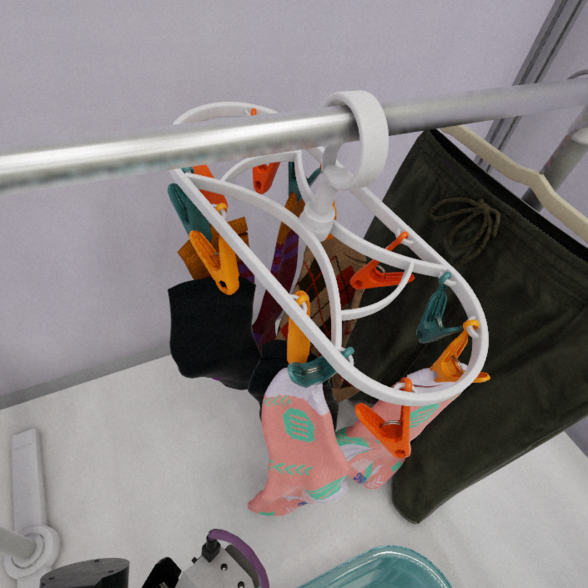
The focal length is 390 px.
The cream trouser hanger @ (565, 215) to the pink sock @ (308, 422), how far? Use a full sentence.
A straight line from the cream trouser hanger @ (565, 215) to the pink sock @ (308, 422) would be 287mm long.
Could you work out the distance between the metal clothes rail @ (273, 132) and the surface at (412, 432)? Use a full sentence.
Measured point to point, the metal clothes rail @ (273, 132) and the surface at (412, 432) are 338mm apart.
I want to know how far the white clip hanger @ (200, 201) is from the camera. Use a full sentence.
The distance between the lens and the white clip hanger @ (200, 201) is 280mm.
Tell me whether the metal clothes rail @ (273, 132) is closer to the camera than the black sock @ (196, 321). True or false?
true
How far back from the lens is the cream trouser hanger @ (565, 215)? Use a full sentence.
From the look of it, the cream trouser hanger @ (565, 215) is 339mm from the camera.
How much larger is the depth of the surface at (504, 536) than that of the pink sock @ (308, 422)? Use a full sentence.
Subtracting the depth of the pink sock @ (308, 422) from that of the surface at (504, 536) gives 281mm.
